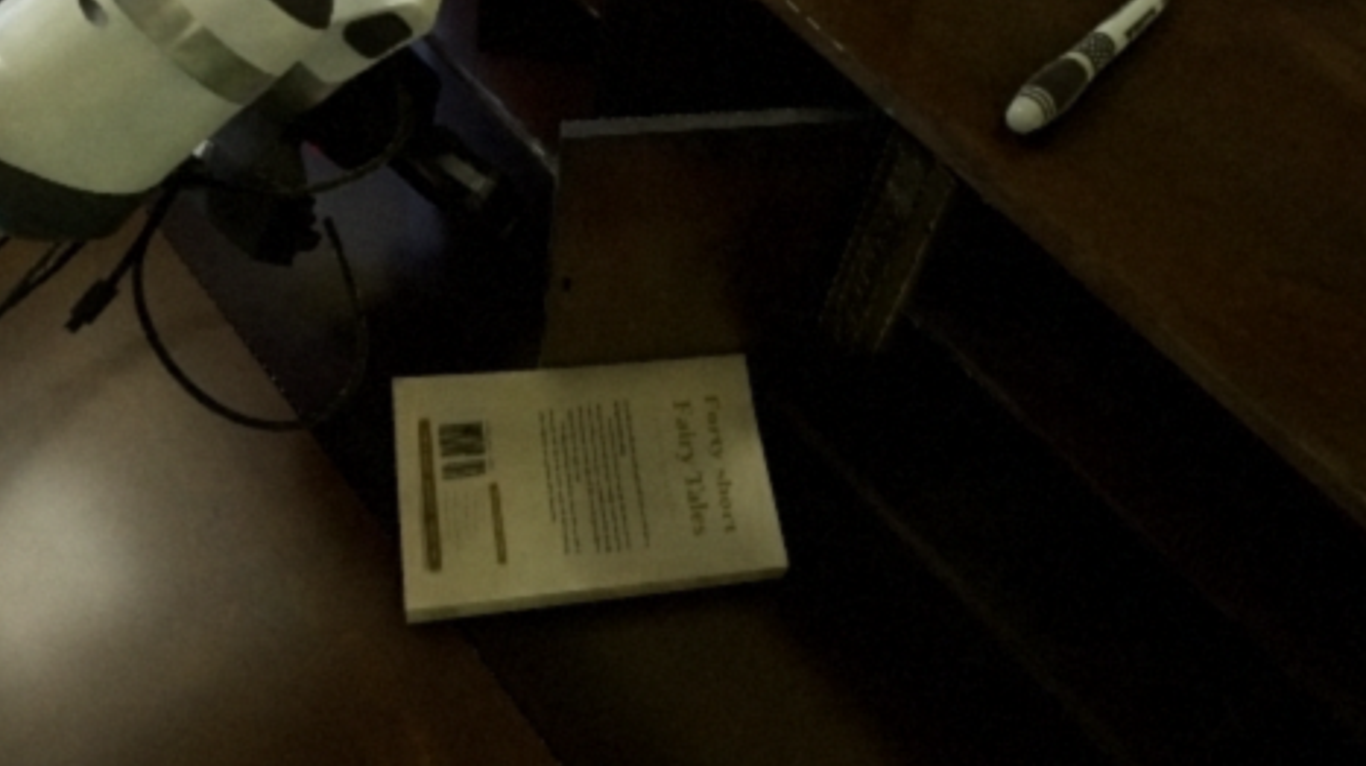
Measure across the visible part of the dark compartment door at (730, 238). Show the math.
Actual size ≈ 14.9 cm
Endpoints: (550, 238), (832, 238)
Size in pixels = 832 - 550 = 282 px
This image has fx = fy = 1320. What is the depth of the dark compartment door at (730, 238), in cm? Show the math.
Distance from the camera = focal length * actual size / size in pixels = 1320 * 14.9 / 282 = 69.7 cm
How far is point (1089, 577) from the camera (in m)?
0.73
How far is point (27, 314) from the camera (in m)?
0.76
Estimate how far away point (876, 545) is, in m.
0.73
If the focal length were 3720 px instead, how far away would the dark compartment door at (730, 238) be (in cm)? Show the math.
Distance from the camera = focal length * actual size / size in pixels = 3720 * 14.9 / 282 = 196.6 cm
